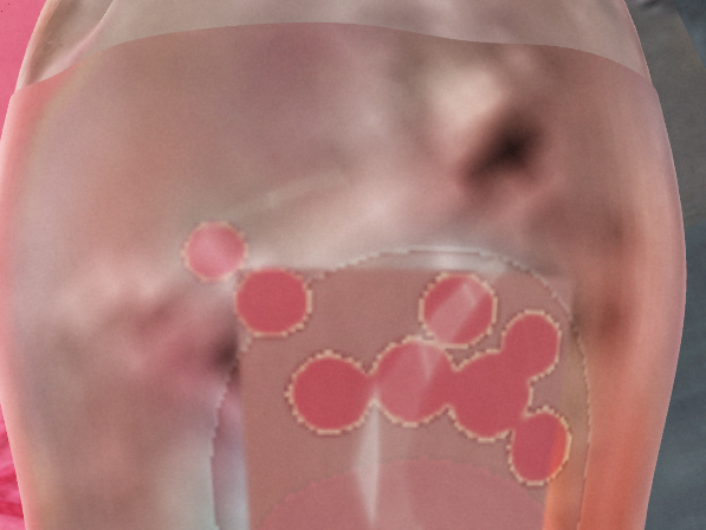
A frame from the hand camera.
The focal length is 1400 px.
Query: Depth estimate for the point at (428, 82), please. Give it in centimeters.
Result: It's 11.1 cm away.
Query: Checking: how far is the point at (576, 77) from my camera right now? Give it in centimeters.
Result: About 11.8 cm from the camera.
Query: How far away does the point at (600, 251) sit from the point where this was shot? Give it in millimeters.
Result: Estimated at 116 mm.
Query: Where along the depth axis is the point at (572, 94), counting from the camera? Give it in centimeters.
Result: Roughly 11.7 cm.
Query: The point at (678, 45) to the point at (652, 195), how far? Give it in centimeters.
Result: Looks like 14.1 cm.
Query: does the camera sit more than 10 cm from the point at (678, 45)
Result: Yes
